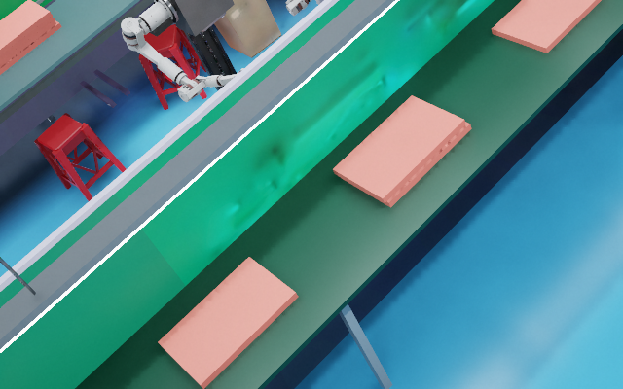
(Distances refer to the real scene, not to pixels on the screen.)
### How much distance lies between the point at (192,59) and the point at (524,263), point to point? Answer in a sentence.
My estimate is 2.82 m.

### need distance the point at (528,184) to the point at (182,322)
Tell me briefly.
~1.96 m

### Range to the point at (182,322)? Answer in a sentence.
The point at (182,322) sits about 3.52 m away.

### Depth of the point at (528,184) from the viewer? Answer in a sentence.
The depth is 4.43 m.

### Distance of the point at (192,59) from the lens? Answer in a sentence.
It's 5.86 m away.

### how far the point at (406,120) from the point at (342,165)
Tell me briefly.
roughly 0.35 m

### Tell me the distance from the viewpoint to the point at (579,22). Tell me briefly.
Close to 3.92 m.

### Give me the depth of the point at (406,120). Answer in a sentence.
It's about 3.80 m away.

